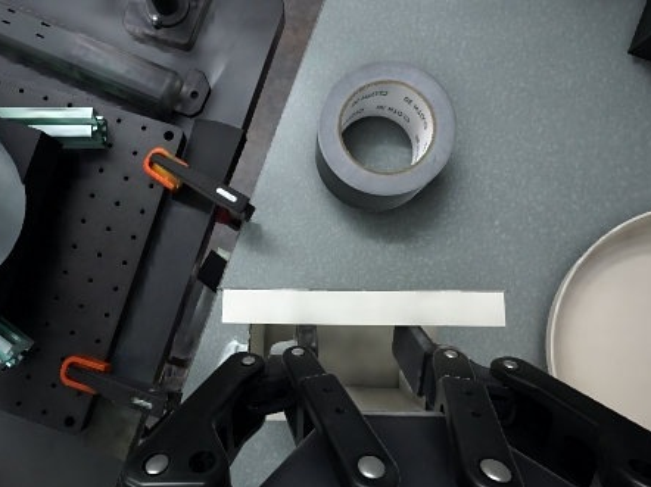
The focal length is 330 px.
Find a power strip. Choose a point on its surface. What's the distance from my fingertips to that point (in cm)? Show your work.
Where the fingertips would meet: at (354, 330), depth ~ 17.1 cm
Power strip: at (156, 89), depth ~ 30.8 cm
Ahead = object depth - fingertip depth = 30.8 - 17.1 = 13.7 cm
Right of the fingertips ~ -15.7 cm
Down from the fingertips ~ -20.4 cm
Total distance = sqrt(ahead**2 + right**2 + down**2) = sqrt(13.7**2 + (-15.7)**2 + (-20.4)**2) = 29.2 cm
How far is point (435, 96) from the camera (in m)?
0.279
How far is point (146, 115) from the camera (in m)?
0.329
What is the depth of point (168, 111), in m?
0.319
